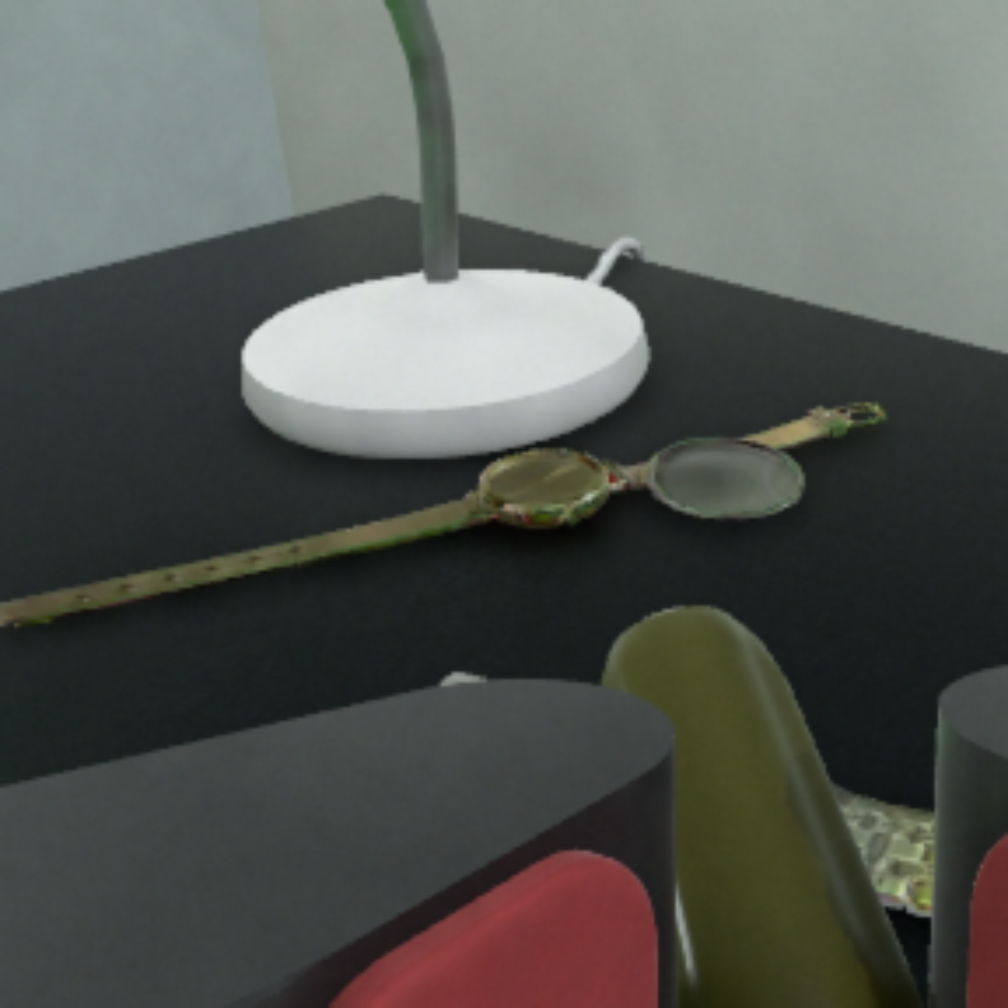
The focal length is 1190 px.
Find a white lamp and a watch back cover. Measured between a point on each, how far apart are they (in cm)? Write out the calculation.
White lamp: at (421, 376), depth ~ 31.6 cm
Watch back cover: at (719, 463), depth ~ 30.0 cm
Offset in the image plane ~ 8.2 cm
Depth offset = 31.6 - 30.0 = 1.6 cm
Total distance = sqrt(offset in the image plane**2 + depth offset**2) = sqrt(8.2**2 + 1.6**2) = 8.4 cm
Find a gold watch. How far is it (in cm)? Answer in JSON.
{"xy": [512, 495], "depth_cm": 28.0}
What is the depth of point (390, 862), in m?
0.066
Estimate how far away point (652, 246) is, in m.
1.076
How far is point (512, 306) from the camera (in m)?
0.349
